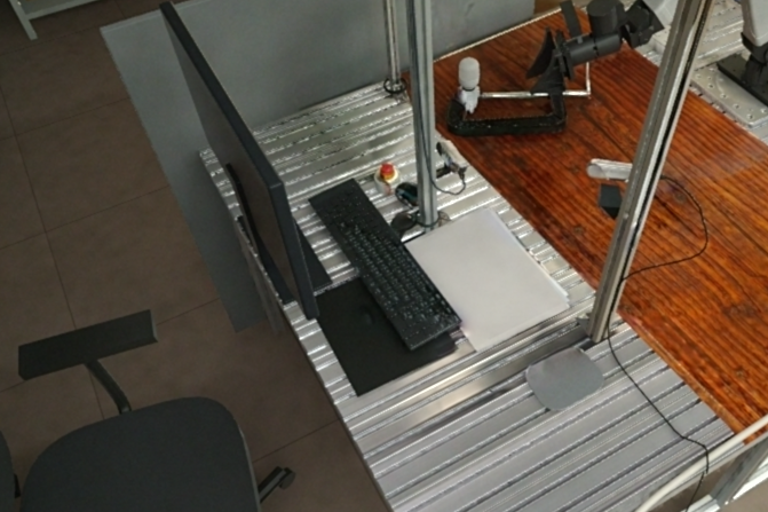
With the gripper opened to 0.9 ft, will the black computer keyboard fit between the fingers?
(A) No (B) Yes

B

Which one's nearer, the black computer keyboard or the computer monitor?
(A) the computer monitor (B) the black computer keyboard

A

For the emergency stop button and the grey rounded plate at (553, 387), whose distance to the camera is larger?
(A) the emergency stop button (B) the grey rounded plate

A

